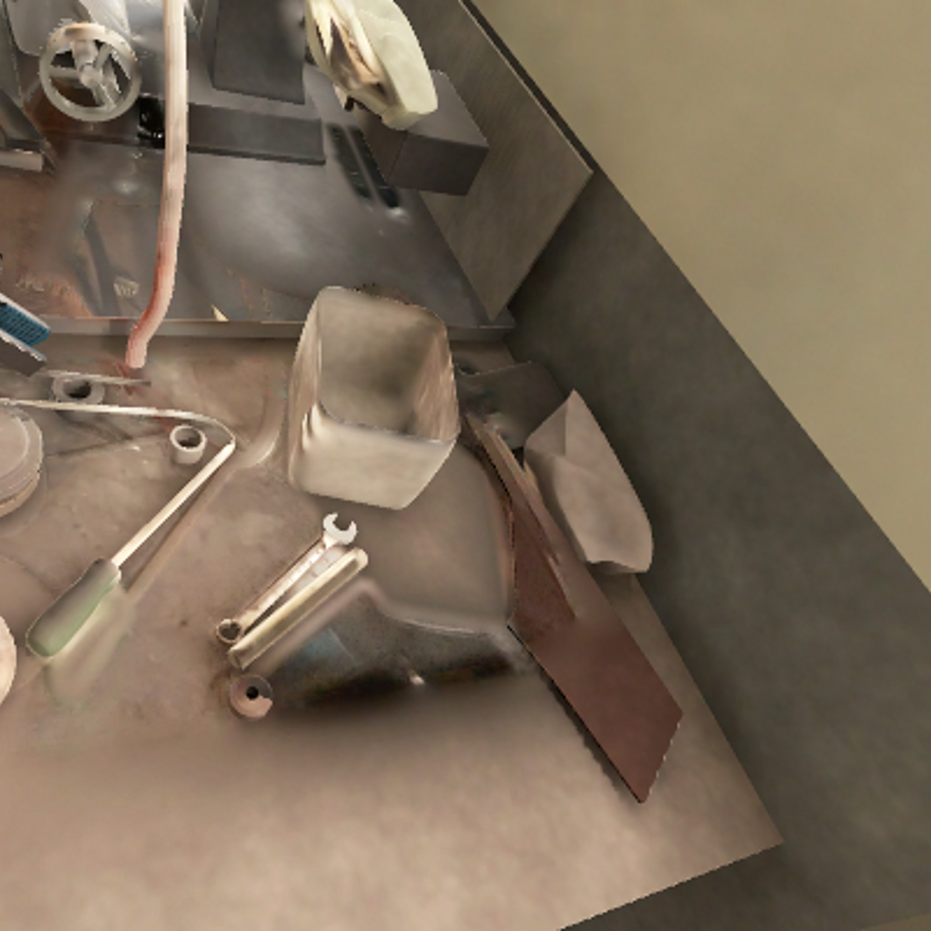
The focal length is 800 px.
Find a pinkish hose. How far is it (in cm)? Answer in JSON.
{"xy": [175, 187], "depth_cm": 64.1}
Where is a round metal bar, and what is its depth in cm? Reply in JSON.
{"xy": [261, 638], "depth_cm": 59.9}
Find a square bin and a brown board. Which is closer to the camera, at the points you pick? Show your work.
Square bin: pixel (378, 371), depth ≈ 82.0 cm
Brown board: pixel (624, 722), depth ≈ 65.4 cm
Depths: 65.4 < 82.0
Closer to the camera: brown board
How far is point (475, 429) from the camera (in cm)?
83.5
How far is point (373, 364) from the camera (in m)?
0.81
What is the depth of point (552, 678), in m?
0.67
